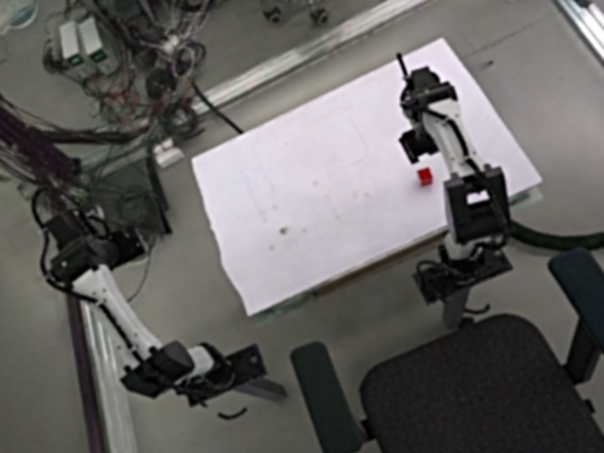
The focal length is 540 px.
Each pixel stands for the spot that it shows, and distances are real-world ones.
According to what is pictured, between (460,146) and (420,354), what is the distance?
0.652 m

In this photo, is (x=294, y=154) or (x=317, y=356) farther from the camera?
(x=294, y=154)

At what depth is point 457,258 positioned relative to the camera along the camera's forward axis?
1.151m

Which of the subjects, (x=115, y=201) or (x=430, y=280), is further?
(x=115, y=201)

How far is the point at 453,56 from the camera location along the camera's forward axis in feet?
4.958

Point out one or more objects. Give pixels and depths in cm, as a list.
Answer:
- power supply (89,33): 246.7 cm

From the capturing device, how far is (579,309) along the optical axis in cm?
113.7

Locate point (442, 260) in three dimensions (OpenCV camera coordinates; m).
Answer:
(0.301, 0.072, 1.196)

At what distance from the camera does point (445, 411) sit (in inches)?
52.55

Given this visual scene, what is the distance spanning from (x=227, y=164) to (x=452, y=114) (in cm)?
74.1

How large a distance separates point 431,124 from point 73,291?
27.15 inches

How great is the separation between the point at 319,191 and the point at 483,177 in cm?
63.1

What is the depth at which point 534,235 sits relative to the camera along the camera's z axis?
1828mm

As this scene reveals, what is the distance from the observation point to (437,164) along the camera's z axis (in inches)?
55.47

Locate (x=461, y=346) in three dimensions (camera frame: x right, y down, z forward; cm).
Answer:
(39.4, 29.8, 138.1)

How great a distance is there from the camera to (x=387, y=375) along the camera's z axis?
139.1 centimetres

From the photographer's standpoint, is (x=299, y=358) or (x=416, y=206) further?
(x=416, y=206)

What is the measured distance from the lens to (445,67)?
1504mm
